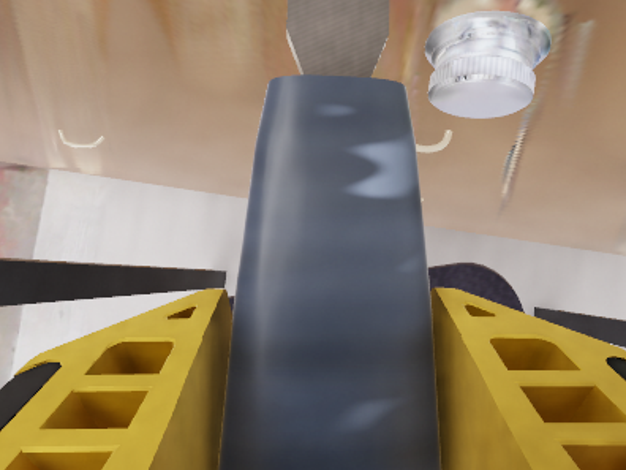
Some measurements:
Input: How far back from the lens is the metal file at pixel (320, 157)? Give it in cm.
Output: 8.1 cm
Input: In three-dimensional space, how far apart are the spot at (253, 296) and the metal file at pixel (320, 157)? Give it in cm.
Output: 2.8 cm
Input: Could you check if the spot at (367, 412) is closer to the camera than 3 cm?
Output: no
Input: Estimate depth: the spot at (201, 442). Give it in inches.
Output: 2.7 in
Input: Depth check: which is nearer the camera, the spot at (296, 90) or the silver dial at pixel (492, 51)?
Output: the spot at (296, 90)
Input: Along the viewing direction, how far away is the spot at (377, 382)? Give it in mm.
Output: 75 mm
